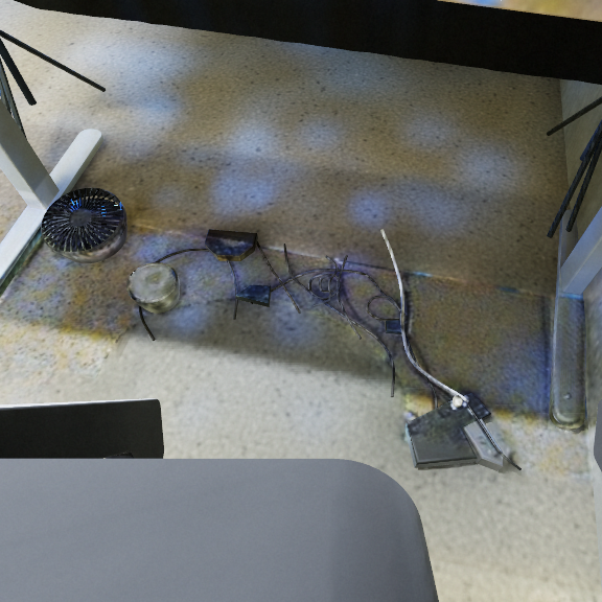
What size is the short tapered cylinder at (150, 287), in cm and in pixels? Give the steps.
Real size ≈ 12.0 cm
Edge pixels: (126, 287), (179, 287)
Size in pixels = 179 − 126 = 53 px
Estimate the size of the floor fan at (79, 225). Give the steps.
Real size ≈ 21.3 cm
Edge pixels: (41, 225), (127, 225)
Size in pixels = 127 − 41 = 86 px
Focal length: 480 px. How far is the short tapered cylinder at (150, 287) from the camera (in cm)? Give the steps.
Depth = focal length × real size / size in pixels = 480 × 12.0 / 53 = 108.7 cm
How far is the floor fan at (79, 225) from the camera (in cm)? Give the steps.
Depth = focal length × real size / size in pixels = 480 × 21.3 / 86 = 118.9 cm
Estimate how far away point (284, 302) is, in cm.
121.8
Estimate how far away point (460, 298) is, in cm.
124.5
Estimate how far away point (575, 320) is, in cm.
118.3
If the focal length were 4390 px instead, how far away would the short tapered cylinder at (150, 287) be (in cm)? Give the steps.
Depth = focal length × real size / size in pixels = 4390 × 12.0 / 53 = 994.0 cm
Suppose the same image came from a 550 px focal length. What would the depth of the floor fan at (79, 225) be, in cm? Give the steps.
Depth = focal length × real size / size in pixels = 550 × 21.3 / 86 = 136.2 cm
